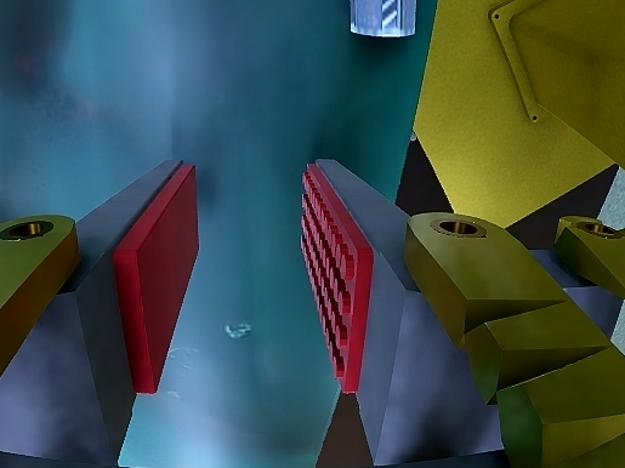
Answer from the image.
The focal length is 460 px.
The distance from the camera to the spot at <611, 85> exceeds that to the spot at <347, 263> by 30.0 centimeters.
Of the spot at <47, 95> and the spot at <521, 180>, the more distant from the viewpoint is the spot at <521, 180>.
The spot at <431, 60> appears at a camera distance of 54.6 centimeters.
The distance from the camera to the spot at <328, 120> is 10.7 centimeters.
